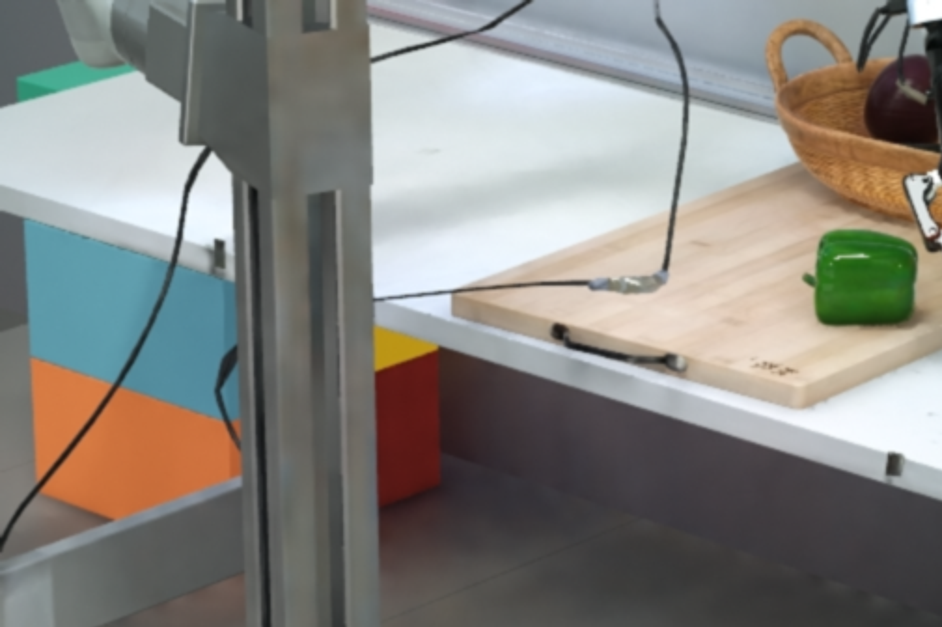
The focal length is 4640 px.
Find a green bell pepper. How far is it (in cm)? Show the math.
Pixel: (866, 290)
Edge pixels: (802, 278), (917, 278)
Size in pixels = 917 − 802 = 115 px
True size ≈ 9.4 cm
Distance from the camera = focal length × true size ÷ size in pixels = 4640 × 9.4 ÷ 115 = 379.3 cm
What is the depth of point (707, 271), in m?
3.798
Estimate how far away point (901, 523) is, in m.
4.587
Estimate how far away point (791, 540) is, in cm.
469.6
